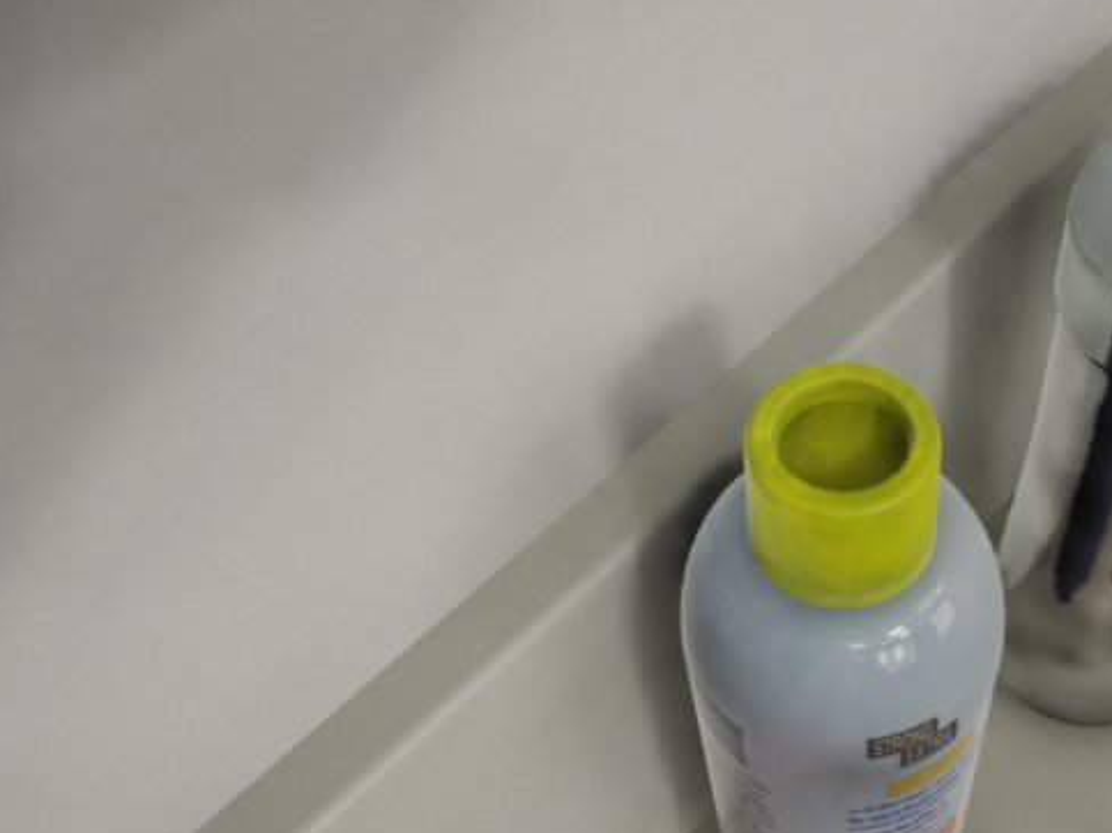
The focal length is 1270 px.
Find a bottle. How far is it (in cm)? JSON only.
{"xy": [885, 714], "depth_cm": 22.1}
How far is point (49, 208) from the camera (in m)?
0.14
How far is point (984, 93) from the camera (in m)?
0.29
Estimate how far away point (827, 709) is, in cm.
22.0
